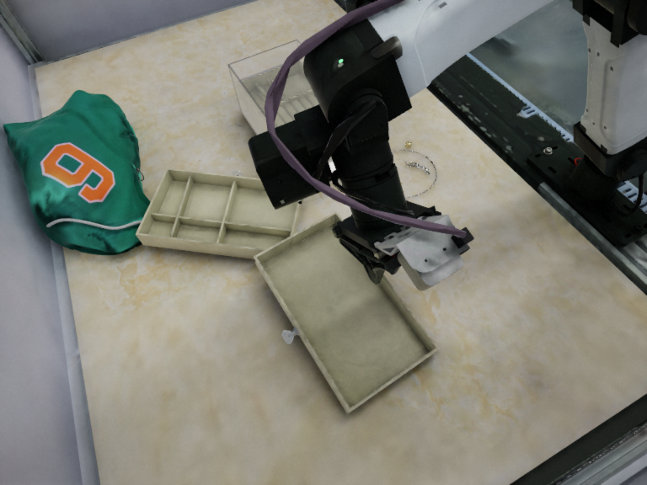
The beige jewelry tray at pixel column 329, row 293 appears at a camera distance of 54.6 cm.
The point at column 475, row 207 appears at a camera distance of 63.7 cm.
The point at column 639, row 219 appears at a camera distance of 59.3 cm.
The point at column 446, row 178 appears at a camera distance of 67.2 cm.
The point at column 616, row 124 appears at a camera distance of 46.3 cm.
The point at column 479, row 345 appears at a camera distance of 51.9 cm.
